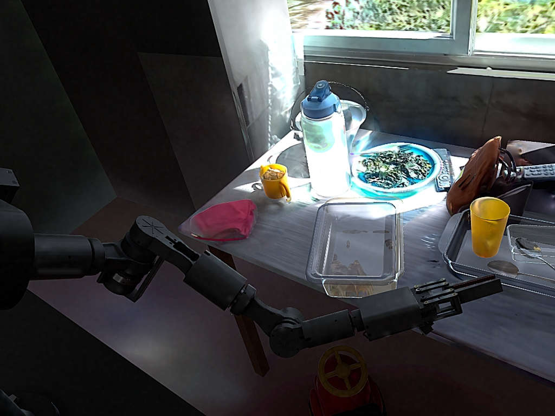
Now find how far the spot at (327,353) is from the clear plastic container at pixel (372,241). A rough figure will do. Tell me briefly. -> ~18in
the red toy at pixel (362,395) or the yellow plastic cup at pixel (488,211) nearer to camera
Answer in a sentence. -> The closer one is the yellow plastic cup.
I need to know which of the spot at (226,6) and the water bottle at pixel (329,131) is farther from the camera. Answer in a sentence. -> That would be the spot at (226,6).
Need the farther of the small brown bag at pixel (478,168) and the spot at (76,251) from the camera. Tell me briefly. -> Looks like the small brown bag at pixel (478,168).
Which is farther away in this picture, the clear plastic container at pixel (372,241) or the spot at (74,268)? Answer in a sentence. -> The clear plastic container at pixel (372,241) lies farther out.
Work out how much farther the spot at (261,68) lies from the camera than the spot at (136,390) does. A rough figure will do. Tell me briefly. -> Roughly 48in.
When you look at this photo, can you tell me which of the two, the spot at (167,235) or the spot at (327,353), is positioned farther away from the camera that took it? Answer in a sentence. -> My answer is the spot at (327,353).
